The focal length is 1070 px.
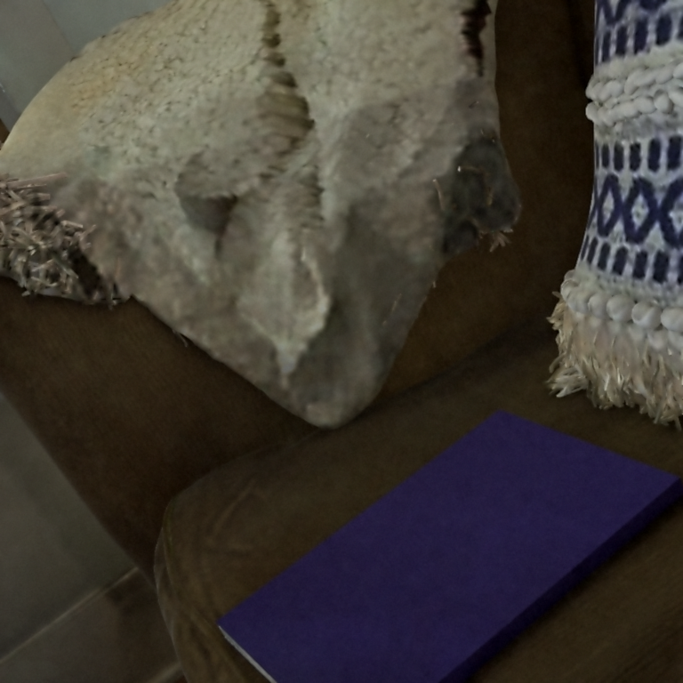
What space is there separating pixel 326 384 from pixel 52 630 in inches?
28.41

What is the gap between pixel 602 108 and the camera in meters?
0.69

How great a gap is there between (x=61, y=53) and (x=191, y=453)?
1.929 ft

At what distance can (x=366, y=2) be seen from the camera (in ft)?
2.92

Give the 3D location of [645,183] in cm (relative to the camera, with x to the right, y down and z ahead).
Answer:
(18.3, -9.5, 64.5)

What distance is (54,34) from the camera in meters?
1.21

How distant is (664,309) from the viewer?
24.40 inches

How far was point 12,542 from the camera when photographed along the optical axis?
1.34 meters

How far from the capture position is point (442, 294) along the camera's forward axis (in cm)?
93.6

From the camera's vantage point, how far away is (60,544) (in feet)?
4.48

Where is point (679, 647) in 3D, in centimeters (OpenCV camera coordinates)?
(15.6, 14.1, 49.1)

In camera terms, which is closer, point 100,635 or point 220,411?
point 220,411

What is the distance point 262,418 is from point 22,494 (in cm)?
57.0

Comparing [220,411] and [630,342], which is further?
[220,411]

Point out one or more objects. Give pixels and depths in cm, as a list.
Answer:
- cream blanket [178, 180]: 82.7 cm
- purple book [413, 616]: 56.2 cm

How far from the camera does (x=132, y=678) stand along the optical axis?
1431 millimetres

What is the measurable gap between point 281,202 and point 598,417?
11.65 inches

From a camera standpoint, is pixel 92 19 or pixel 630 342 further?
pixel 92 19
